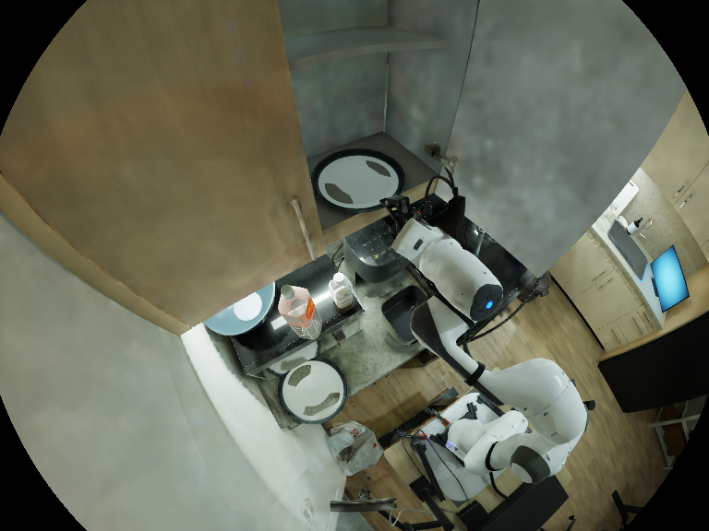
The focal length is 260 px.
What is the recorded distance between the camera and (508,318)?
115.1 centimetres

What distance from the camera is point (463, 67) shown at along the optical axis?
412 mm

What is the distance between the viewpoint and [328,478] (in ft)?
2.935

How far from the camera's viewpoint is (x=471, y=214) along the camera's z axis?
2.234 ft

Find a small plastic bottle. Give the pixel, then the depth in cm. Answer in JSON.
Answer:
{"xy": [343, 294], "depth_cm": 75.8}

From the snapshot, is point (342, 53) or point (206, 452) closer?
point (342, 53)

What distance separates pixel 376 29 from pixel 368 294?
3.431 ft

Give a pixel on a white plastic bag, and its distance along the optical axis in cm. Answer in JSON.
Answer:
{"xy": [366, 451], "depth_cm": 132.5}

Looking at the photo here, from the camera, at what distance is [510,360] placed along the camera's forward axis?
1802 millimetres

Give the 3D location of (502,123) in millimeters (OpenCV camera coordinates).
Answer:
(317, -305, 435)

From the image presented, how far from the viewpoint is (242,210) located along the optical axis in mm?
404

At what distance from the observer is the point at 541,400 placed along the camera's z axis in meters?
0.313

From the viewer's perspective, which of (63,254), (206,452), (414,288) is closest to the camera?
(63,254)

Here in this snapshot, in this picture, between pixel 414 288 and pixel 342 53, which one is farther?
pixel 414 288

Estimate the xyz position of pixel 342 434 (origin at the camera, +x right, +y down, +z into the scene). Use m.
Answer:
(-0.071, 1.047, 1.373)

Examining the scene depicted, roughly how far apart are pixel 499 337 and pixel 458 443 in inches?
54.23

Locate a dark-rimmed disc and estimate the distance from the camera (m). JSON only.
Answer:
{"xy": [377, 188], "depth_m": 0.673}

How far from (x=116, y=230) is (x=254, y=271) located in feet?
1.026

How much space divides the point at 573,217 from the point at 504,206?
186 millimetres

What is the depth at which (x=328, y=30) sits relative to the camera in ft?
1.460
